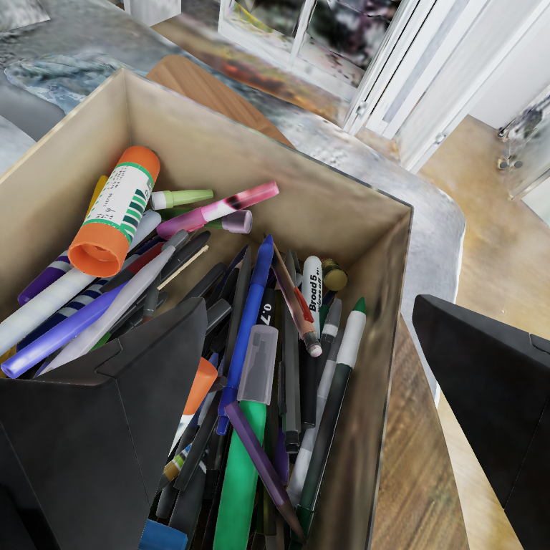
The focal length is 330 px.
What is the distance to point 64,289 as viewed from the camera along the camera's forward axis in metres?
0.170

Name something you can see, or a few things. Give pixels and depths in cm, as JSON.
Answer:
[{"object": "pink highlighter", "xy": [235, 203], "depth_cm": 22.6}, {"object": "glue stick", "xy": [131, 185], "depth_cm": 20.2}, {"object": "purple pencil", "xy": [270, 474], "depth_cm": 15.7}]

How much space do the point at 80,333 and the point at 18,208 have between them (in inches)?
2.67

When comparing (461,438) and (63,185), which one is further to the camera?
(461,438)

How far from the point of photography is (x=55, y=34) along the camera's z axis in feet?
3.412

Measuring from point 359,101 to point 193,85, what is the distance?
160.9 centimetres

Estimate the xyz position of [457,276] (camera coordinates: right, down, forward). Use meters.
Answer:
(0.602, 0.004, 1.101)

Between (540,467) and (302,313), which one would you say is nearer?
(540,467)

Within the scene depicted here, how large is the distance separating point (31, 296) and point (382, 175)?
1.174 m

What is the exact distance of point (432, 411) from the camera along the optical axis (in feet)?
0.887

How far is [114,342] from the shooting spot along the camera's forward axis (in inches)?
2.95

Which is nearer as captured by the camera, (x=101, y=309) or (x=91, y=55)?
(x=101, y=309)

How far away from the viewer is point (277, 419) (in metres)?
0.185

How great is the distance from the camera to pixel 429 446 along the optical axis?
25.7 cm

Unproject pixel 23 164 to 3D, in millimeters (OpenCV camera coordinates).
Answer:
(-114, -50, 151)

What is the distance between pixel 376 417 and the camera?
15.1 centimetres

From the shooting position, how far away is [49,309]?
0.163 m

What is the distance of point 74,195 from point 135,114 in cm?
6.7
